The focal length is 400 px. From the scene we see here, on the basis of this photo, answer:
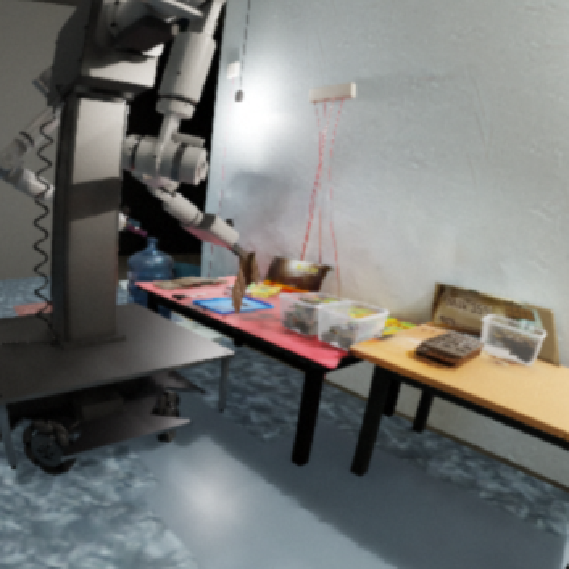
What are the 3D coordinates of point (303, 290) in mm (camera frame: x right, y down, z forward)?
(75, 25, 1544)

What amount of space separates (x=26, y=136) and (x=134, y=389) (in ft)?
2.762

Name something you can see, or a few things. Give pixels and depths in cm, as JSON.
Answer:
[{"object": "clear container", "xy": [502, 331], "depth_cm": 94.7}]

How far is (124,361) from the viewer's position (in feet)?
2.616

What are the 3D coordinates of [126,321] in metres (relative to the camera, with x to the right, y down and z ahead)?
(-0.460, 0.102, 1.089)

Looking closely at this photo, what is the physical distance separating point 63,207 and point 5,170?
366mm

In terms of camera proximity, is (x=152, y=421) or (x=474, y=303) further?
(x=474, y=303)

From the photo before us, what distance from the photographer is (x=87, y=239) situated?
0.828 m

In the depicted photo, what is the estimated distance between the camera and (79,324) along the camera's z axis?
846 mm

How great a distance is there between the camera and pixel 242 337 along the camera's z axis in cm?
111.5

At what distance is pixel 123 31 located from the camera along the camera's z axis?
2.083 ft

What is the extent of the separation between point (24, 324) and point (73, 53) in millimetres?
734

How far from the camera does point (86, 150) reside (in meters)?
0.783

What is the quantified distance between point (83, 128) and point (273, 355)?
0.735m

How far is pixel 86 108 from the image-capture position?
0.759m

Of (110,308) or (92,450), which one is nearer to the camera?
(92,450)

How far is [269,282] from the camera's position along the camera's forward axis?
1.671 meters

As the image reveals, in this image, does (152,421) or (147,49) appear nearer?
(147,49)
